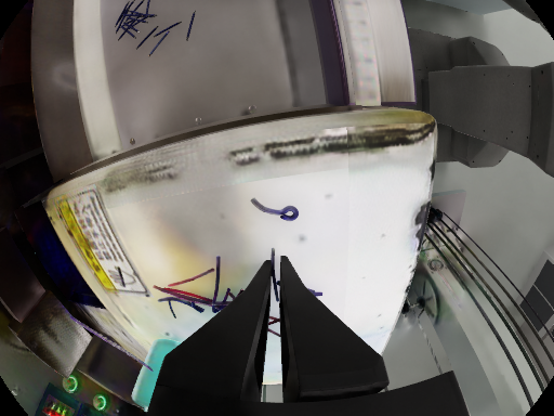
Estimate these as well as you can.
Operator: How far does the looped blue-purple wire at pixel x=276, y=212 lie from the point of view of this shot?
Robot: 9.5 centimetres
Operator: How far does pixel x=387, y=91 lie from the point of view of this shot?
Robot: 9.0 centimetres
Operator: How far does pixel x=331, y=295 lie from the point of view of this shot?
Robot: 12.3 centimetres
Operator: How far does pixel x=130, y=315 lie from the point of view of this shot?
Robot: 14.6 centimetres
